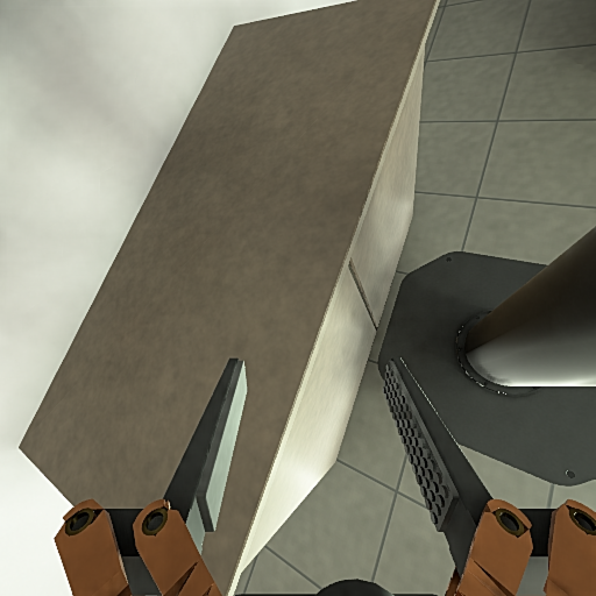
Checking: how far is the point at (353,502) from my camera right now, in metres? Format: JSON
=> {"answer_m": 0.986}
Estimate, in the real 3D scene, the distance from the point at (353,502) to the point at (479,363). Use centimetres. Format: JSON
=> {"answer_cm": 75.2}
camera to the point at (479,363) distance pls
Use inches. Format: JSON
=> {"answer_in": 22.7}
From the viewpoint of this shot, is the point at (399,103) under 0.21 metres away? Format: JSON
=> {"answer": false}
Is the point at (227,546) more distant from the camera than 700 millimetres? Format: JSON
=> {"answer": false}
